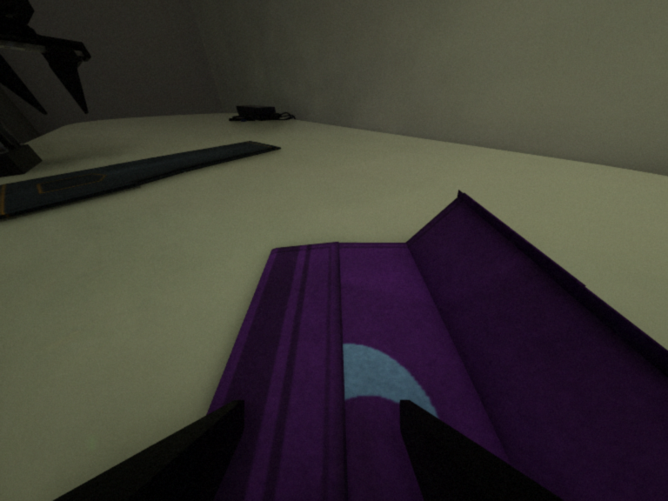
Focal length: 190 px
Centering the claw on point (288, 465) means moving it 1.3 cm left and 2.7 cm down.
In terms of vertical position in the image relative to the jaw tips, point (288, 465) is further down.
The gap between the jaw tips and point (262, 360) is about 5.2 cm.
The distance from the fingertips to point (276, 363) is 4.6 cm.
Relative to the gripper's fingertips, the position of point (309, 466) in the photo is lower.
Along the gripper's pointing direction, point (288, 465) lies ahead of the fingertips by 1.0 cm.
